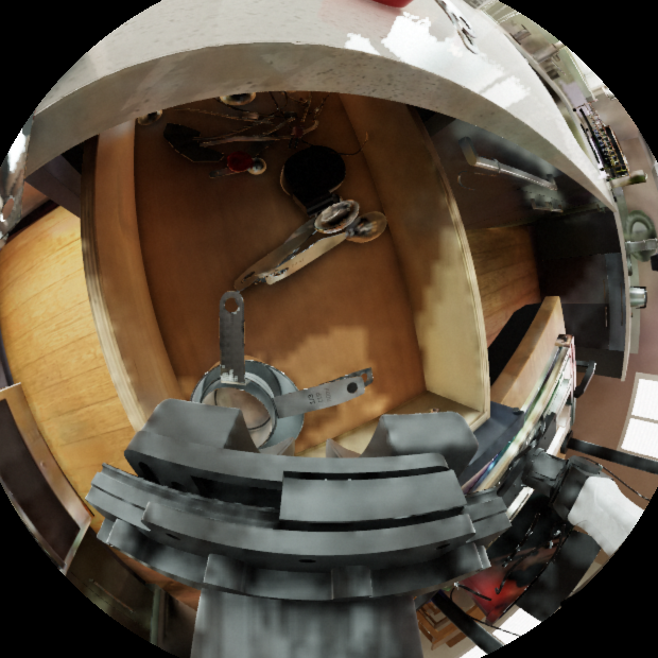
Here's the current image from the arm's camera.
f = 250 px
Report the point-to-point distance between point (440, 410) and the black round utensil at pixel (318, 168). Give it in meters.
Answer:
0.267 m
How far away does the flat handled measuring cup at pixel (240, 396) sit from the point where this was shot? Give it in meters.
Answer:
0.191 m
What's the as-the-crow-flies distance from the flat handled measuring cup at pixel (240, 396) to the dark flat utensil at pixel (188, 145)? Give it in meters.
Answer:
0.240 m
